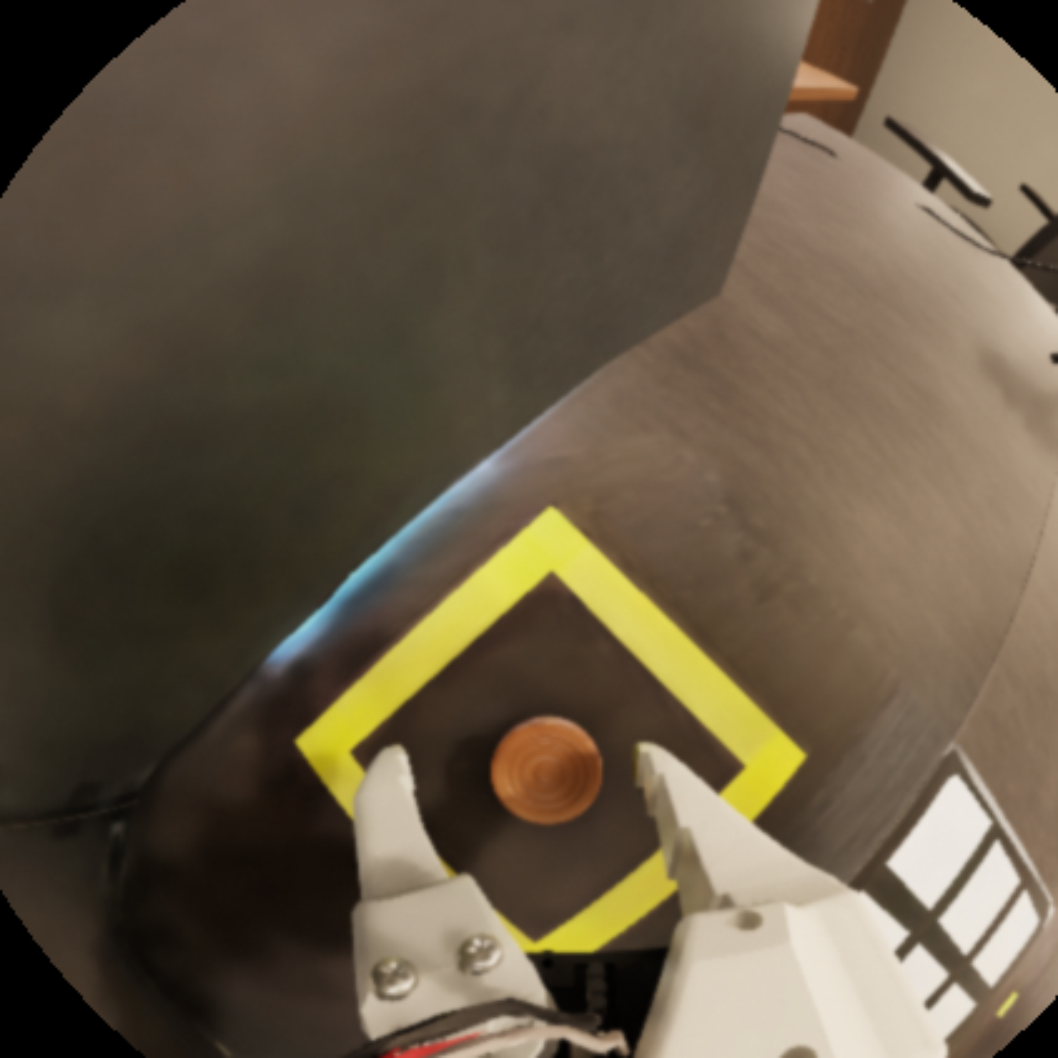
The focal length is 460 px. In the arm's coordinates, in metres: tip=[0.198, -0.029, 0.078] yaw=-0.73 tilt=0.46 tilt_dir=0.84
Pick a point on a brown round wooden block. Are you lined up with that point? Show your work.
Brown round wooden block: pixel (542, 755)
Going straight down, the gripper lands at: (579, 744)
Offset right in the picture ≈ -0.012 m
Offset up in the picture ≈ -0.004 m
Picture right, in the arm's axes = (cos(yaw), sin(yaw)) = (cos(-0.73), sin(-0.73)) = (0.745, -0.667)
Picture up, in the arm's axes = (-sin(yaw), cos(yaw)) = (0.667, 0.745)
Move = offset right × picture right + offset up × picture up = -0.012 × (0.745, -0.667) + (-0.004) × (0.667, 0.745) = (-0.012, 0.005) m
Goal = tip + move = (0.198, -0.029) + (-0.012, 0.005) = (0.186, -0.024) m
Length of the move = √((-0.012)² + 0.005²) = 0.013 m
Lined up (within 0.02 m)? 0.013 < 0.02, so yes
